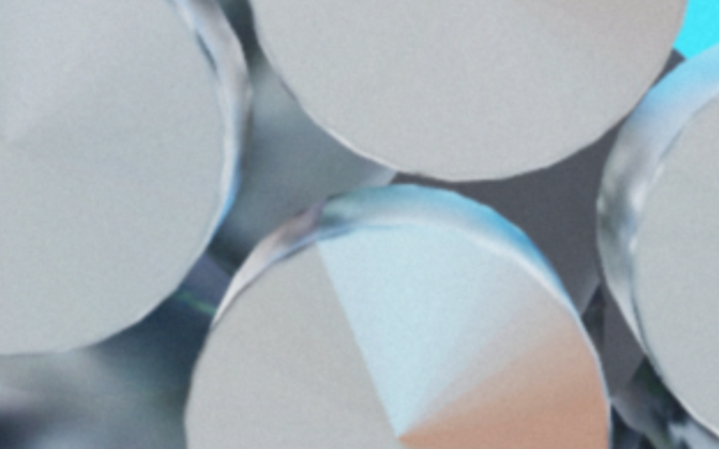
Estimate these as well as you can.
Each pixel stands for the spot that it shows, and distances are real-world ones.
Calculate the distance from pixel column 153, row 240 to pixel column 314, row 153. Round it. Answer: about 2 centimeters
Find the distance between the light grey cap at column 478, row 33 and the camera. Round it. Answer: about 10 centimeters
What's the range from the camera to pixel column 314, row 153? Round it. Answer: about 12 centimeters
Could you check if pixel column 153, row 240 is closer to the camera than 5.9 centimeters? Return a boolean. Answer: false
Guess how far pixel column 699, row 305 is from the lens. Round it. Answer: about 10 centimeters
If you measured from the camera, how much farther would pixel column 685, row 440 be than pixel column 14, row 31? Round it. Answer: about 3 centimeters
For the log: distance between pixel column 14, row 31 and pixel column 445, row 236? Round it. Answer: about 3 centimeters
